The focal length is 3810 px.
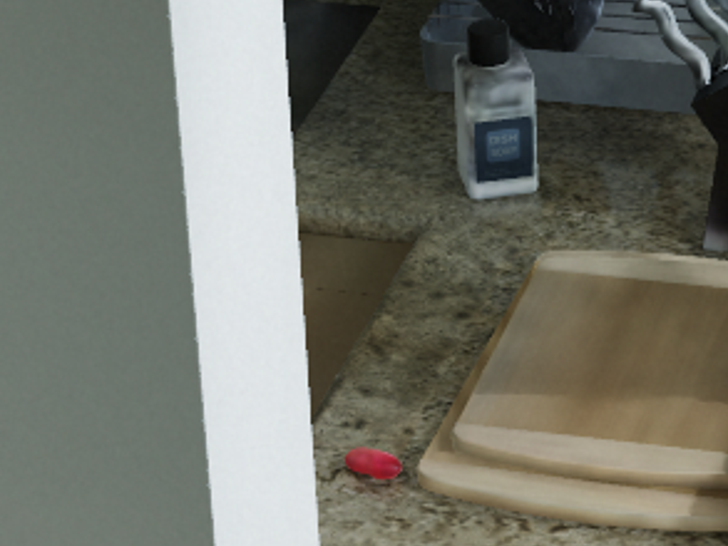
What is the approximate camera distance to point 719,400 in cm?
338.8

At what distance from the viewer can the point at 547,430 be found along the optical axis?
3.359m

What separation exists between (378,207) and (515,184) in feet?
0.451

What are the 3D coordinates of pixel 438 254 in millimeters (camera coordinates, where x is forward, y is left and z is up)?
(3713, -72, 18)

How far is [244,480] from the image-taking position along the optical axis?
5.534 ft

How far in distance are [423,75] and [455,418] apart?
723mm

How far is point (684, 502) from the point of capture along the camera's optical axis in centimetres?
327.7

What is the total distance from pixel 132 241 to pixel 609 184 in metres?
2.255

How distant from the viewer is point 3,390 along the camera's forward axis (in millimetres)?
1649

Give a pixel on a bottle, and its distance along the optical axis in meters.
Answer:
[500, 95], 3.750 meters

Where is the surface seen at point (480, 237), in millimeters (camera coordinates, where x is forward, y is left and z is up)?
(3739, -114, 35)

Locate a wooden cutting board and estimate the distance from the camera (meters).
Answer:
(592, 336), 3.497 meters

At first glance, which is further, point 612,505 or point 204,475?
point 612,505

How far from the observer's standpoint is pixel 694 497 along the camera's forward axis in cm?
328.3

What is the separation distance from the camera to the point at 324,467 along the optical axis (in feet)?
11.105

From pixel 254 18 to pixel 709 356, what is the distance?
6.119ft

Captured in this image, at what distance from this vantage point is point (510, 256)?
3701mm

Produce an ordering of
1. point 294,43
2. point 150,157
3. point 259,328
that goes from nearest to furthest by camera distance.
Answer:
point 150,157
point 259,328
point 294,43

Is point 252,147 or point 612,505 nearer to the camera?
point 252,147
